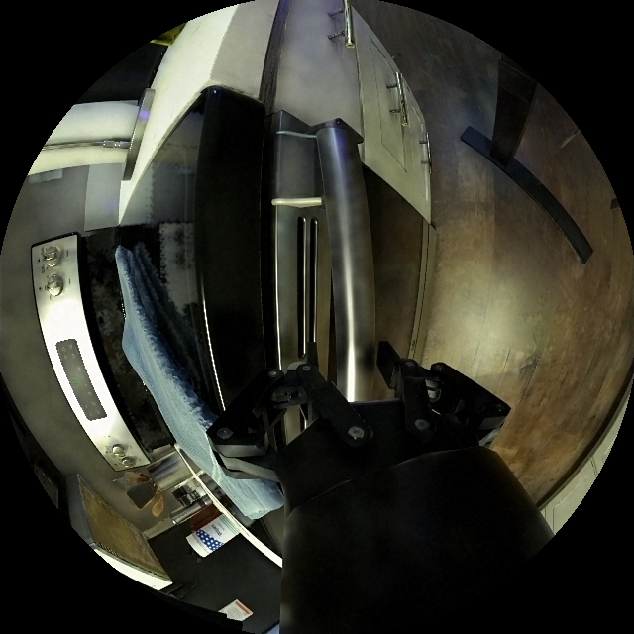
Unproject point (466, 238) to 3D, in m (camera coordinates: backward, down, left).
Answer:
(-0.698, -0.308, -0.584)

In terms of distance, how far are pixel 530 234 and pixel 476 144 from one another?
0.391m

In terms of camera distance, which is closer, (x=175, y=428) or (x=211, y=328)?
(x=211, y=328)

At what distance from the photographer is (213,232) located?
0.094m

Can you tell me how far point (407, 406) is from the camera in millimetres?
82

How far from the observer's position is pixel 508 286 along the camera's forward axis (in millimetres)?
632

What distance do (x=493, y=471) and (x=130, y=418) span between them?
0.832 m

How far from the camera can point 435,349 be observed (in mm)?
883

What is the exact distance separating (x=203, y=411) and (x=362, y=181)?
17.8 centimetres

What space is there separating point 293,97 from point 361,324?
0.199 metres

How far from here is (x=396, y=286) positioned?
0.375 m

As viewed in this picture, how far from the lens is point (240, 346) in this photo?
12.2 centimetres

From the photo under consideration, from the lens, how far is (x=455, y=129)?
0.559m

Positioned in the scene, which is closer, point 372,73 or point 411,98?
point 372,73

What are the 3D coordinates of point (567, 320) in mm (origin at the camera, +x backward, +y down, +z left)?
(-476, 14, -995)

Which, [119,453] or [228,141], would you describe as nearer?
[228,141]

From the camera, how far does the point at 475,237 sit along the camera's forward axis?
0.671m
